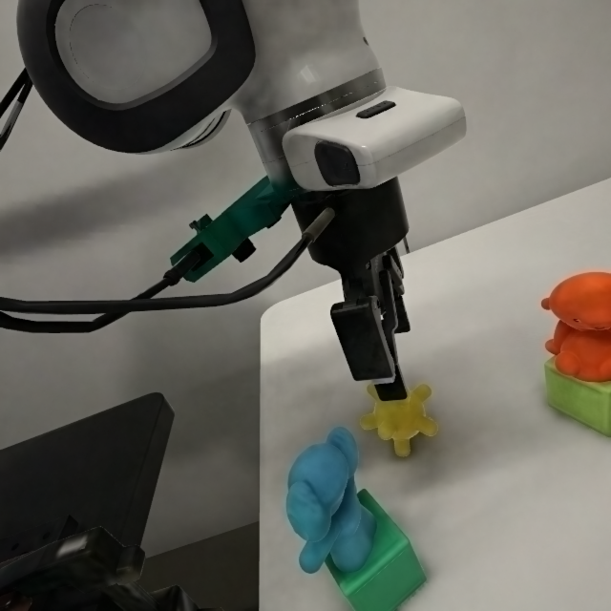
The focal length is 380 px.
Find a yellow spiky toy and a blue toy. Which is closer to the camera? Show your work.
Yellow spiky toy: at (408, 419), depth ≈ 35.5 cm
Blue toy: at (337, 521), depth ≈ 23.9 cm
Depths: 23.9 < 35.5
Answer: blue toy
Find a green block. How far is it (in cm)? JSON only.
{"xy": [373, 582], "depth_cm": 25.2}
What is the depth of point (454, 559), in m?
0.286
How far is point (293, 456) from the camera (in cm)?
42.3
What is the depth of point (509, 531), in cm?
28.9
